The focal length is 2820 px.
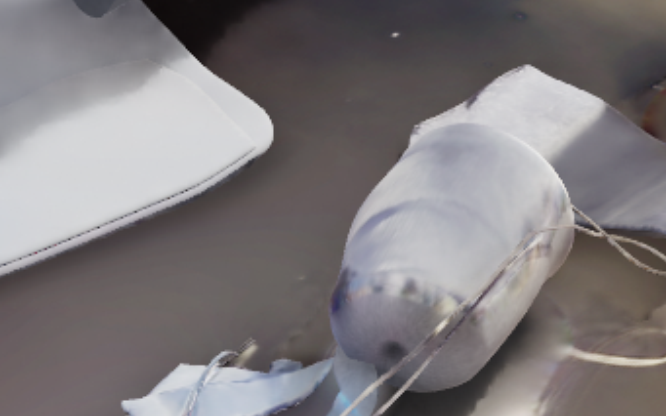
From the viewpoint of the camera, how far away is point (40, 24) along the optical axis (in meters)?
0.764

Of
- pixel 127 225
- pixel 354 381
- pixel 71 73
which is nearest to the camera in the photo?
pixel 354 381

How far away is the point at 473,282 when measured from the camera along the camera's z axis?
627mm

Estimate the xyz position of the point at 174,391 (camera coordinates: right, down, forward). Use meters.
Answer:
(-0.036, 0.041, 0.637)

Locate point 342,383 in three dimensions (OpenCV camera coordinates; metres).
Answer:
(0.002, 0.040, 0.634)

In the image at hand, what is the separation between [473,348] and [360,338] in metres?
0.026

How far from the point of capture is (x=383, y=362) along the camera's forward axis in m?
0.634

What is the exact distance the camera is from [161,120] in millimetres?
723

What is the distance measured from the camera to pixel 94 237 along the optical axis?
2.268 feet

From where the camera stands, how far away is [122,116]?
726mm

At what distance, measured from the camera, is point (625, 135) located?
71.4 centimetres

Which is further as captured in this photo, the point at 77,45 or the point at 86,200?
the point at 77,45

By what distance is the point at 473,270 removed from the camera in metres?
0.628

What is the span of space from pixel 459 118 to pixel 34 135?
0.109 m

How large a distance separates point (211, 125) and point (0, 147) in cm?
5.4

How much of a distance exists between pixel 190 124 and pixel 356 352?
10.9 centimetres

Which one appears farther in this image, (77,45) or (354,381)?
(77,45)
